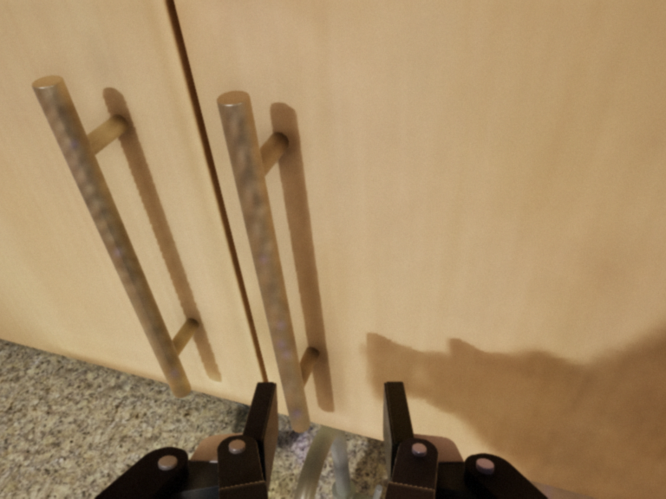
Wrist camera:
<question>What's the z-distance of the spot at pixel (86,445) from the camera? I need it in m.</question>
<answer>1.04m</answer>
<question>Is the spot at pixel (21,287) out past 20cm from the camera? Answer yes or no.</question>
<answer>Yes</answer>
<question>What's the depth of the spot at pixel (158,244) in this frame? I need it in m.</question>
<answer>0.31m</answer>
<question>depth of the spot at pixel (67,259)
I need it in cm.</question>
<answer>35cm</answer>
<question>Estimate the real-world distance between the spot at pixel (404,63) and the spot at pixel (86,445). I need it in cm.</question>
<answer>108cm</answer>
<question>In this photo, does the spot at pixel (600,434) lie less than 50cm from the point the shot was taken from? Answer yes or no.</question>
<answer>Yes</answer>
